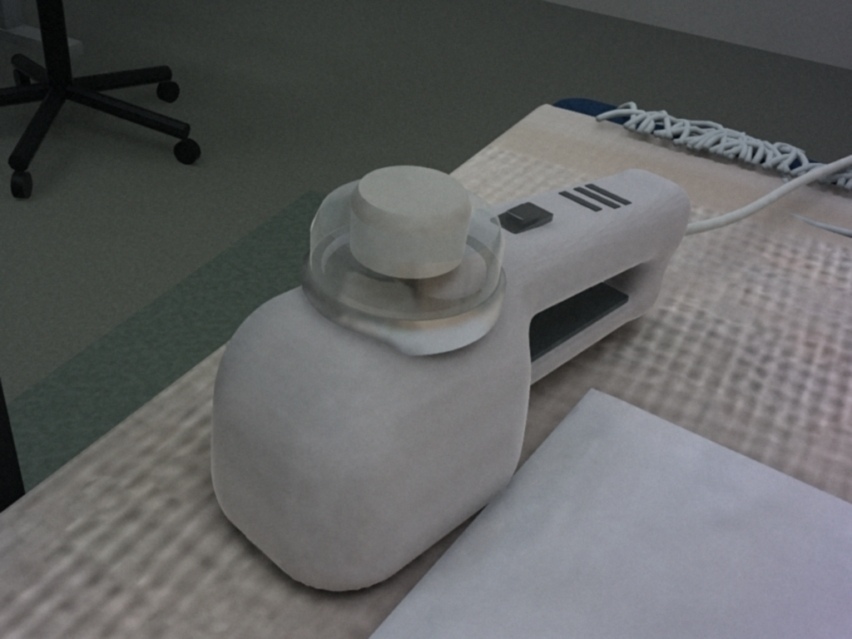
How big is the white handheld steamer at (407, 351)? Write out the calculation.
Actual span ≈ 14.8 cm
Opposite edges: (252, 542), (536, 194)
Span in pixels = √((536 - 252)² + (542 - 194)²) = 449 px
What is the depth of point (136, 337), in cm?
154.4
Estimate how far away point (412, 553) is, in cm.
28.1
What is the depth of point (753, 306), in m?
0.43
